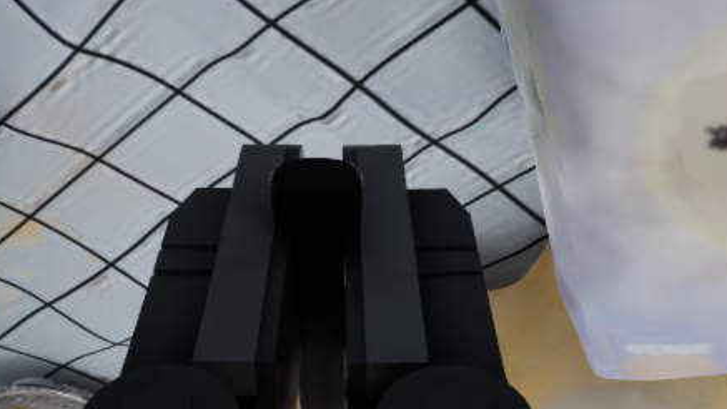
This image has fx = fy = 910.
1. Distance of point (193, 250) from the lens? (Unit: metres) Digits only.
0.092
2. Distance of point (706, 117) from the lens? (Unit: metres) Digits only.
0.159
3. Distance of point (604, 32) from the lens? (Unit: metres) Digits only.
0.147
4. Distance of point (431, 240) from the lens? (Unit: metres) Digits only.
0.094
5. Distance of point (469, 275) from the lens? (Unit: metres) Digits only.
0.090
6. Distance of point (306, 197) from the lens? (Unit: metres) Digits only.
0.083
